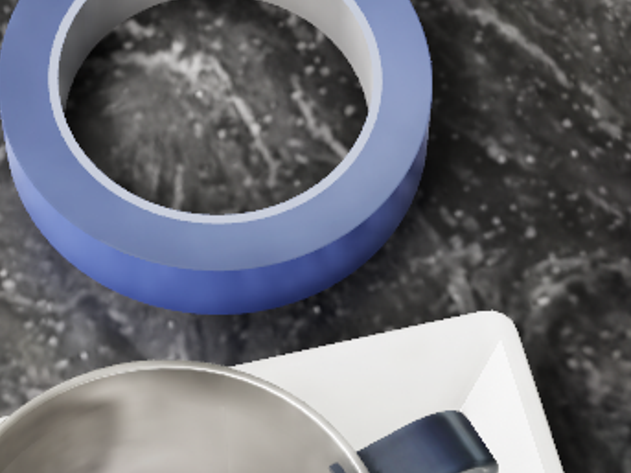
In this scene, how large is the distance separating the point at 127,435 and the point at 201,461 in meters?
0.021

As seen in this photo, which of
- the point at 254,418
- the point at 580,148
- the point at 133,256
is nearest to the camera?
the point at 254,418

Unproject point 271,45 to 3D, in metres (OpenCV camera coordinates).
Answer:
(-0.011, -0.049, 0.713)

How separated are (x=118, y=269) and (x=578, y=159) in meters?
0.120

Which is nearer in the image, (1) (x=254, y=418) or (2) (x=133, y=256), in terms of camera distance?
(1) (x=254, y=418)

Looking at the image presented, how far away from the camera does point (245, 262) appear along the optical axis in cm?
65.6

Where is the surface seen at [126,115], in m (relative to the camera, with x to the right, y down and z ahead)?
(-0.047, -0.030, 0.702)

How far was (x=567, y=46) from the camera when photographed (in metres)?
0.714

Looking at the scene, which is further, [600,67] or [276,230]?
[600,67]

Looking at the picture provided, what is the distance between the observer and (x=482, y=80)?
0.709 metres

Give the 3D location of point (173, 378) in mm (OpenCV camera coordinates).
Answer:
(-28, 28, 553)

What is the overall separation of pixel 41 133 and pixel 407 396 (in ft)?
0.355

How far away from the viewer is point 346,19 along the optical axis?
695mm

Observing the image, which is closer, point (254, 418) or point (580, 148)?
point (254, 418)

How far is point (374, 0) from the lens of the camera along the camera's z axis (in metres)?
0.690

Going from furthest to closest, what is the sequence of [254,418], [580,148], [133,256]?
[580,148] > [133,256] > [254,418]

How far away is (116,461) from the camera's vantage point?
1.911 ft

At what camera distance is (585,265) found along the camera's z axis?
68.5 cm

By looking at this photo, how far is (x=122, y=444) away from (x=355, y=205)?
112mm

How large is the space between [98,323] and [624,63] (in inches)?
5.93

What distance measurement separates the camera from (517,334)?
0.657m

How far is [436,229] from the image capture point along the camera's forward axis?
27.12 inches

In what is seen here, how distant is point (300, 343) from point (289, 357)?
22 mm
